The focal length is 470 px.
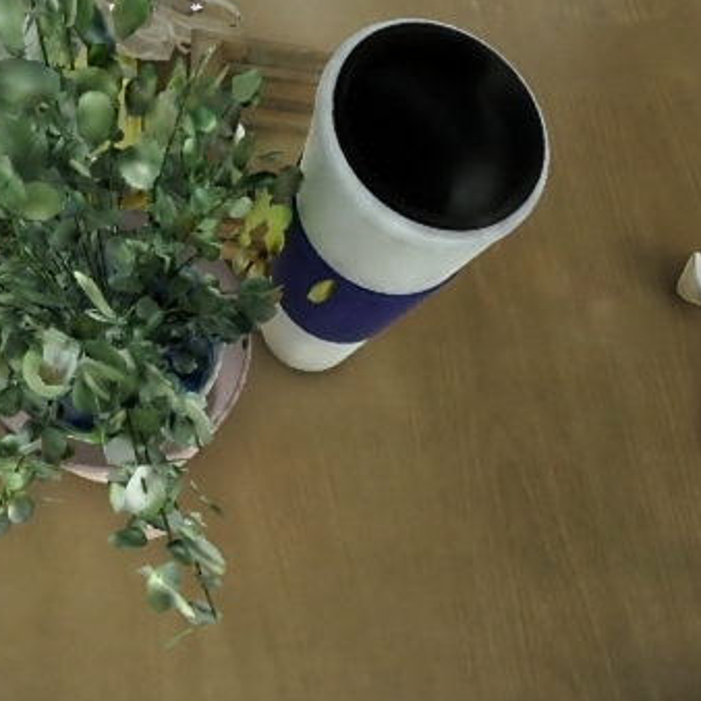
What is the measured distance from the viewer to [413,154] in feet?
0.662

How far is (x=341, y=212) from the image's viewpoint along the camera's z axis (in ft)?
0.616

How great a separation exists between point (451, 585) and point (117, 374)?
10.96 inches

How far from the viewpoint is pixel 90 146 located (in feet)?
0.439

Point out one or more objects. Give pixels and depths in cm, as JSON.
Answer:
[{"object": "white cup", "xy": [330, 243], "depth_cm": 20.3}]

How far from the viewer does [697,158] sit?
0.541 m

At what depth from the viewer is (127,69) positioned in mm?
163

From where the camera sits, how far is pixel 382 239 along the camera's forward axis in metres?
0.187

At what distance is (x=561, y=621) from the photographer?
0.320m

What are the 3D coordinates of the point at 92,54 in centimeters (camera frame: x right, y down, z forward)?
(-7.8, -8.1, 14.4)

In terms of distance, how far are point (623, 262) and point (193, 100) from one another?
393 mm

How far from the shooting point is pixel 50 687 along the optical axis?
18.8 cm

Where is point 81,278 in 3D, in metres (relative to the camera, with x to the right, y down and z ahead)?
(-0.055, -0.013, 0.089)

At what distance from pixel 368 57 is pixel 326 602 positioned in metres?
0.264

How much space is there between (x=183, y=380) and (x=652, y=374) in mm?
371
